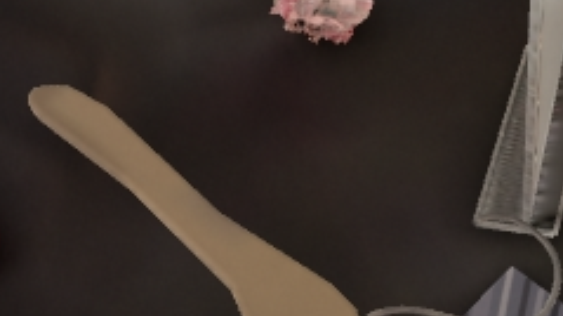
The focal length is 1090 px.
The image puts the pink artificial flower located at (321, 1) at a depth of 689 mm.
The display stand located at (517, 187) lies at roughly 619 mm from the camera.
The display stand located at (517, 187) and the pink artificial flower located at (321, 1) sit about 174 mm from each other.
Relative to the camera, the spot at (330, 22) sits at a depth of 698 mm.
From the lens, the spot at (429, 211) is about 624 mm away.
